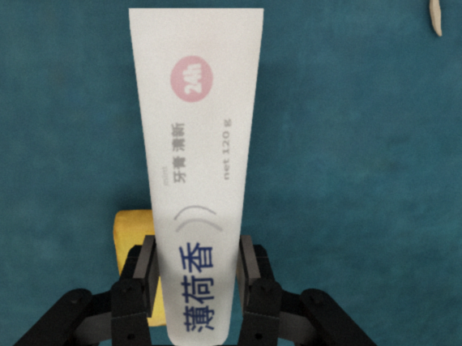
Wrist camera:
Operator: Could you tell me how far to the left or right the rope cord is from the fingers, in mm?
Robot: 140 mm to the right
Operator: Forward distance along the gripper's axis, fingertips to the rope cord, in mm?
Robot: 87 mm
